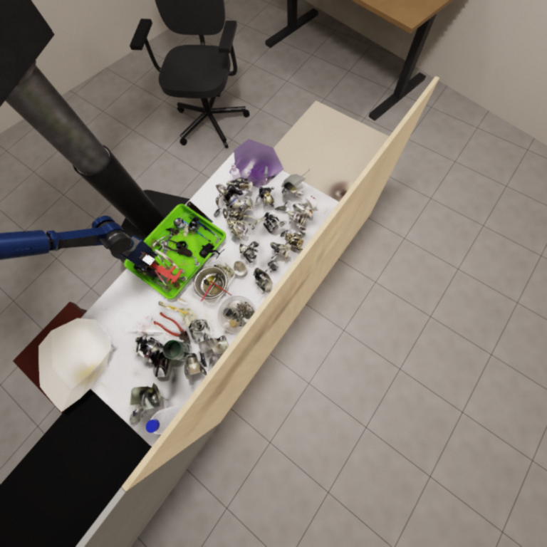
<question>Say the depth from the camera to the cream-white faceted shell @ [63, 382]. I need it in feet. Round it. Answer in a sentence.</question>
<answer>The distance from the camera to the cream-white faceted shell @ [63, 382] is 3 ft.</answer>
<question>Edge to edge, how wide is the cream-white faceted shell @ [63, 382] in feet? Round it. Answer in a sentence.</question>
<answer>The real width of the cream-white faceted shell @ [63, 382] is about 1 ft.</answer>
